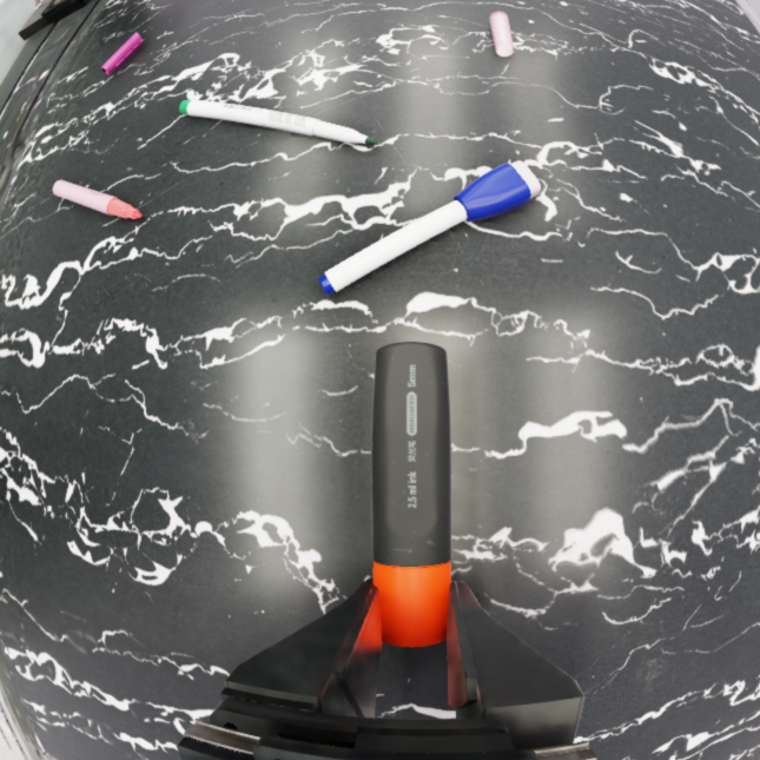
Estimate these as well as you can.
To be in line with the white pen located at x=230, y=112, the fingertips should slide 10.6 centimeters left.
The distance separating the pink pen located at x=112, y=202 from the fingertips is 26.1 centimeters.
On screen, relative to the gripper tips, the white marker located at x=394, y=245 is higher.
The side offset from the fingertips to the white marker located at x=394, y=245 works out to 0.9 centimeters left.
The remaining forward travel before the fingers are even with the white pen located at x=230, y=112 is 1.7 centimeters.
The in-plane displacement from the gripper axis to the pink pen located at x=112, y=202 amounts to 17.5 centimeters left and 19.4 centimeters up.
